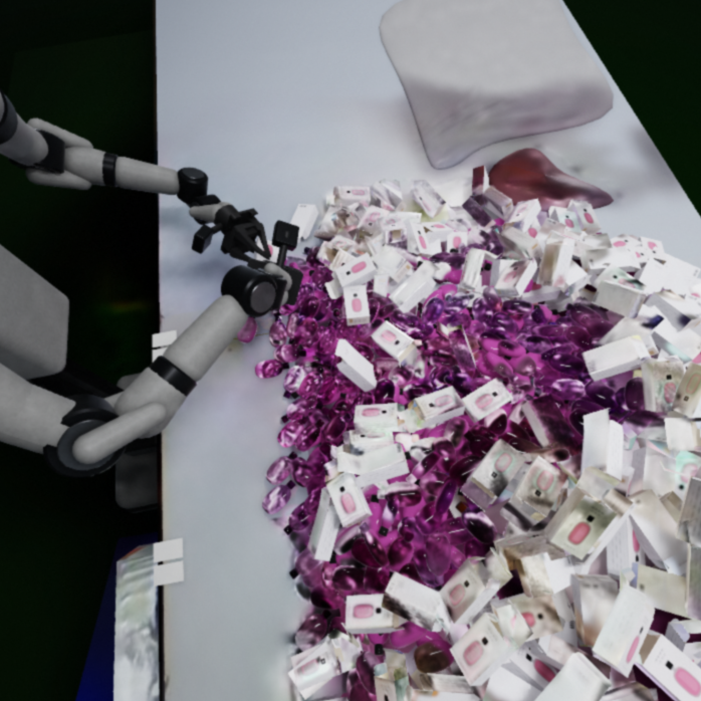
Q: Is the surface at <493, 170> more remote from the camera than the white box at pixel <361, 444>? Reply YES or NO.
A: YES
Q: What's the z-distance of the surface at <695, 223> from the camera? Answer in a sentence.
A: Relative to the camera, the surface at <695, 223> sits at a depth of 1.05 meters.
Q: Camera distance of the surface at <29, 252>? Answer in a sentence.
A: The distance from the camera to the surface at <29, 252> comes out to 1.98 meters.
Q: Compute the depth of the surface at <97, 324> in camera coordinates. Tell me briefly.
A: The surface at <97, 324> sits 1.82 meters from the camera.
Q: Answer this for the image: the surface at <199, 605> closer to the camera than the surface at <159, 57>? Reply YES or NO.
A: YES
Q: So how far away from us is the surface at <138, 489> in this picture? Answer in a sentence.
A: Seen from the camera, the surface at <138, 489> lies at a depth of 1.36 meters.
